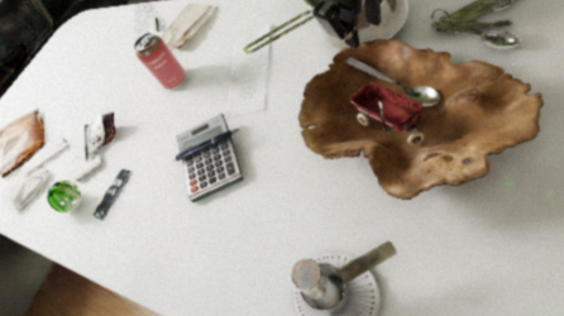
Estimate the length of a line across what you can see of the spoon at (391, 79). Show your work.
Physical size ≈ 15.7 cm
Endpoints: (349, 58), (437, 102)
Size in pixels = √((437 − 349)² + (102 − 58)²) = 98 px
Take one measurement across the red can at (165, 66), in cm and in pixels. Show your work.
Physical size ≈ 13.1 cm
Endpoints: (140, 37), (180, 84)
Size in pixels = √((180 − 140)² + (84 − 37)²) = 62 px
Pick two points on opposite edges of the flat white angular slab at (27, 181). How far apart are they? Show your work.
Physical size ≈ 11.1 cm
Endpoints: (7, 204), (41, 167)
Size in pixels = √((41 − 7)² + (204 − 167)²) = 50 px
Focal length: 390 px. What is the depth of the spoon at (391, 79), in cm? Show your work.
Distance = focal length × physical size ÷ size in pixels = 390 × 15.7 ÷ 98 = 62.5 cm
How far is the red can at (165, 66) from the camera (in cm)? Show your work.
Distance = focal length × physical size ÷ size in pixels = 390 × 13.1 ÷ 62 = 82.4 cm
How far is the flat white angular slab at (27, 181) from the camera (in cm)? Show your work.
Distance = focal length × physical size ÷ size in pixels = 390 × 11.1 ÷ 50 = 86.6 cm
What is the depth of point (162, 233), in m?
0.668
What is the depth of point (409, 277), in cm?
46.5
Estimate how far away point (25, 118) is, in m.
1.101
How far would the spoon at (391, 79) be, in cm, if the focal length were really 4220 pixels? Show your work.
Distance = focal length × physical size ÷ size in pixels = 4220 × 15.7 ÷ 98 = 676.1 cm
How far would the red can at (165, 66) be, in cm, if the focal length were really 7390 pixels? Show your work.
Distance = focal length × physical size ÷ size in pixels = 7390 × 13.1 ÷ 62 = 1561.4 cm
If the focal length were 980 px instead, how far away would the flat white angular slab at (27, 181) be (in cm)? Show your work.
Distance = focal length × physical size ÷ size in pixels = 980 × 11.1 ÷ 50 = 217.6 cm
